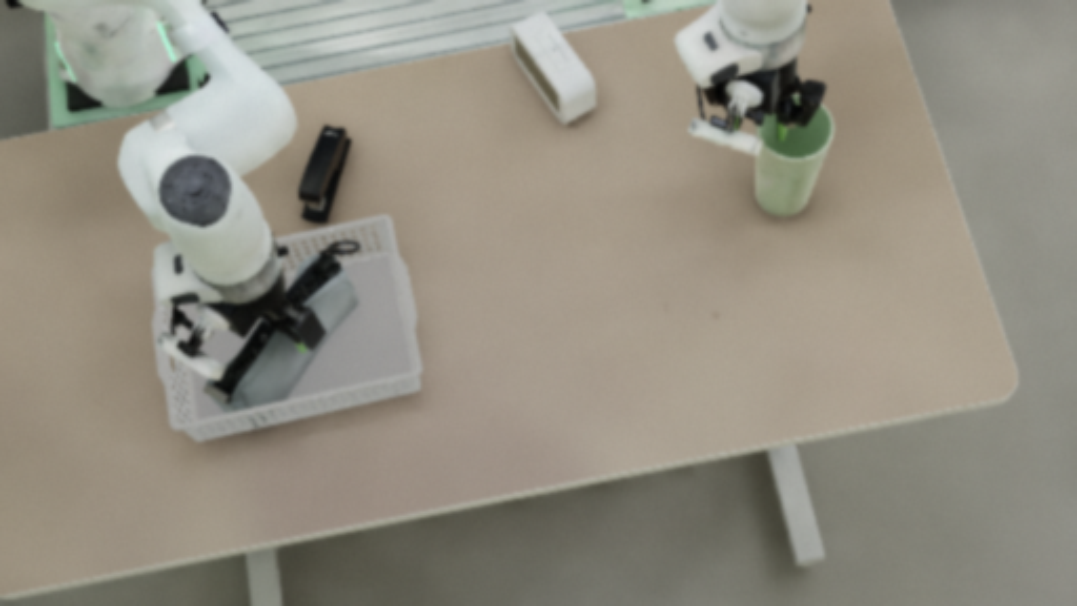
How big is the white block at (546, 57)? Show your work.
Real size ≈ 14.1 cm
Opposite edges: (520, 21), (584, 111)
Size in the image = √((584 − 520)² + (111 − 21)²) = 110 px
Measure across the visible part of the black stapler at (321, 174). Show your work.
Real size ≈ 12.1 cm
Opposite edges: (308, 220), (336, 128)
Size in the image = √((336 − 308)² + (220 − 128)²) = 96 px
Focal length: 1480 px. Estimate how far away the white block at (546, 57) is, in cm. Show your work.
Depth = focal length × real size / size in the image = 1480 × 14.1 / 110 = 189.7 cm
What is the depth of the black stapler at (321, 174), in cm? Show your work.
Depth = focal length × real size / size in the image = 1480 × 12.1 / 96 = 186.5 cm
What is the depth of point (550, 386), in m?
1.732
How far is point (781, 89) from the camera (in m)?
1.592
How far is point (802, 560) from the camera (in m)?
2.458
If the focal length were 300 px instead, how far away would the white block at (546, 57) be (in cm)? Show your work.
Depth = focal length × real size / size in the image = 300 × 14.1 / 110 = 38.5 cm
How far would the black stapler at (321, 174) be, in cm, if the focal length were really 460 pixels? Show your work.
Depth = focal length × real size / size in the image = 460 × 12.1 / 96 = 58.0 cm
